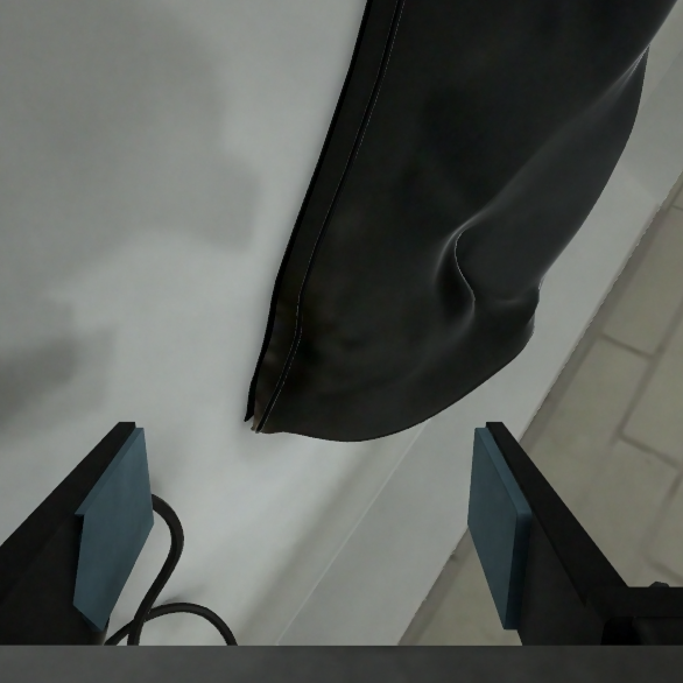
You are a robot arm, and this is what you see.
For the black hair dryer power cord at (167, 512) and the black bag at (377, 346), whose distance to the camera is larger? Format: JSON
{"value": "black bag"}
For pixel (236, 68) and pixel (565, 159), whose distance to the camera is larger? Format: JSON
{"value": "pixel (565, 159)"}
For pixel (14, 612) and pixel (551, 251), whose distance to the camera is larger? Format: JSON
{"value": "pixel (551, 251)"}
